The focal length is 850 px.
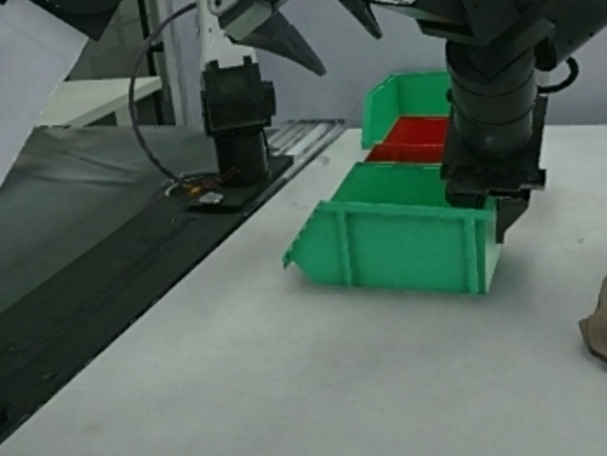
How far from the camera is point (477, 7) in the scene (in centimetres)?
56.2

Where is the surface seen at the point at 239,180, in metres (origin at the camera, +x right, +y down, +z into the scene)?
(-0.080, -0.059, 1.041)

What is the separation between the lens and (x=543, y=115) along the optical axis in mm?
691

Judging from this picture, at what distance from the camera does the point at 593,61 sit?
116.3 centimetres

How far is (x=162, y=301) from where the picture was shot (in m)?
0.771

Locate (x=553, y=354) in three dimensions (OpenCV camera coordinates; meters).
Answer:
(0.177, 0.090, 0.628)

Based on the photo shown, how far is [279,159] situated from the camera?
1.137m

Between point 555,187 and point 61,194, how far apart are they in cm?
61.2

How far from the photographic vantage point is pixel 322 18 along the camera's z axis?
126.5 centimetres

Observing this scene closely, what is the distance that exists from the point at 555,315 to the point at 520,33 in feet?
0.725

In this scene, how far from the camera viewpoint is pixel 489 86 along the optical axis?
1.941 feet

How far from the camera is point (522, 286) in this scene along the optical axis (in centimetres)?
73.4

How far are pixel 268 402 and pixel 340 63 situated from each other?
0.778 meters

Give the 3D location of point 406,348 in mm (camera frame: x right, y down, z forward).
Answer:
(76, 91, 653)

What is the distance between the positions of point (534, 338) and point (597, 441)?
0.129m

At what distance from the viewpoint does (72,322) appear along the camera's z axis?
753 millimetres
